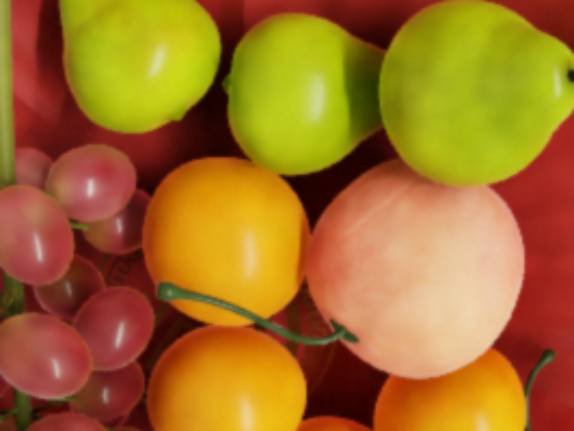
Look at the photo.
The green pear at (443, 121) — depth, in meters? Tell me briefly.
0.101 metres, roughly.
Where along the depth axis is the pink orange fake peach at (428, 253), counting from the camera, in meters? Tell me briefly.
About 0.111 metres from the camera.
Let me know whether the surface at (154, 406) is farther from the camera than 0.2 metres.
No
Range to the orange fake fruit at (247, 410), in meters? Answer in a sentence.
That's 0.131 metres.
